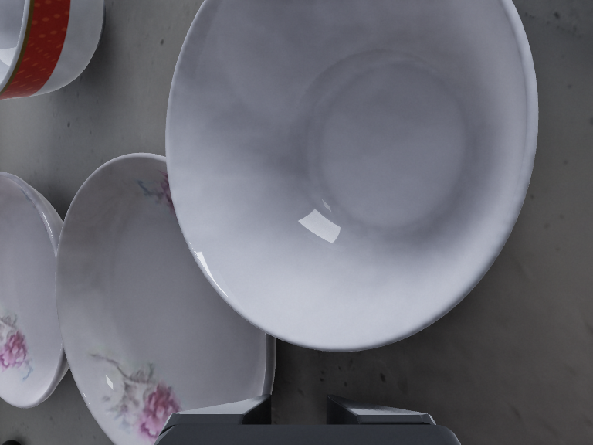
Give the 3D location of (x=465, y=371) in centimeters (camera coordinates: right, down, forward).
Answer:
(5.8, 5.1, 17.1)

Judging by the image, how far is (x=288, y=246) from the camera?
0.176 m

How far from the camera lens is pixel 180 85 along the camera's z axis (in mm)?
163

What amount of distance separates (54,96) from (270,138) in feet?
0.670

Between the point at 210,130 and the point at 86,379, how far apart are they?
0.175m

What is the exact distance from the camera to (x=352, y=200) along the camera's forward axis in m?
0.181

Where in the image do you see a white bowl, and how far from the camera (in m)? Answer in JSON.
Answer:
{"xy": [337, 113], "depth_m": 0.183}

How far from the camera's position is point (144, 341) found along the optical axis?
0.873 ft

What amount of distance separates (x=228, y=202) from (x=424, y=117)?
72 millimetres

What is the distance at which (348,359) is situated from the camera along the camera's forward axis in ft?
0.654

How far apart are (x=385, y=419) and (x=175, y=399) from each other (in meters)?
0.164

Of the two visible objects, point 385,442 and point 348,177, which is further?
point 348,177

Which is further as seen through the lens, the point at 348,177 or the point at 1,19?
the point at 1,19

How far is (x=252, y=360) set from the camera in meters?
0.220

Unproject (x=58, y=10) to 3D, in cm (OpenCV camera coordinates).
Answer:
(-11.0, -9.8, 23.0)

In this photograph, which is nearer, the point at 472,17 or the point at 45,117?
the point at 472,17

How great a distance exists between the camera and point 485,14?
11.4 centimetres

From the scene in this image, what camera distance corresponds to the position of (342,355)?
20.1 cm
